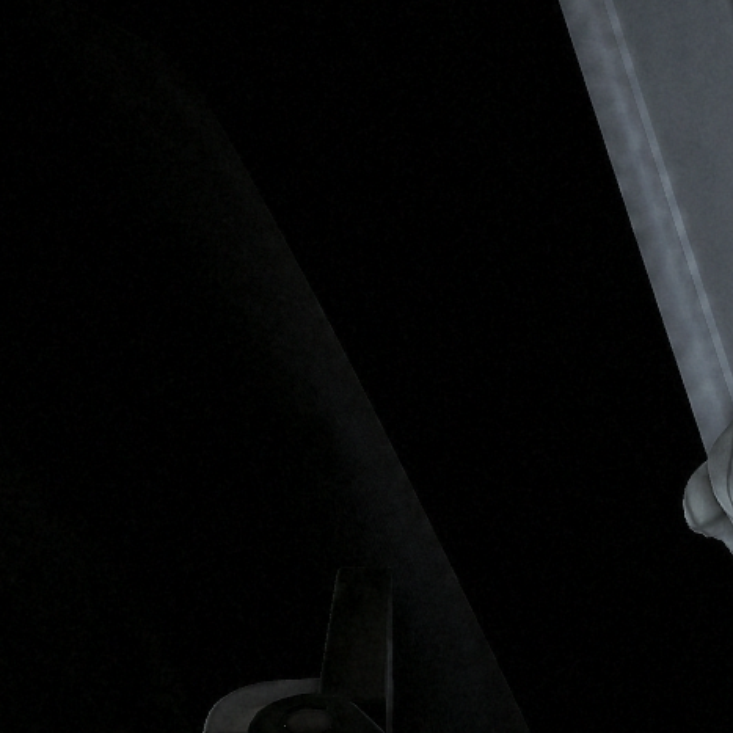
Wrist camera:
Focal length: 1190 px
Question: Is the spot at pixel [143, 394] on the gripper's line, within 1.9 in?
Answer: Nope

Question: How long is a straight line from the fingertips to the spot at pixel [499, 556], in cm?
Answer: Approx. 45.0 cm

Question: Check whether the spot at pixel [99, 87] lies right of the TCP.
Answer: Nope

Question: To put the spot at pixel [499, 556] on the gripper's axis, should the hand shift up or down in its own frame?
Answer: Down

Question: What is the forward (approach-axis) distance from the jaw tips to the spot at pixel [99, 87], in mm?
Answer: Approx. 270 mm

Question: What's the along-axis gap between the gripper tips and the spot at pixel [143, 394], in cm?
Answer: Approx. 17.5 cm

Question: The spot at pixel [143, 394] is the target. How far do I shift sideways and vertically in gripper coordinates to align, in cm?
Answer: Left: 10.7 cm; down: 1.3 cm

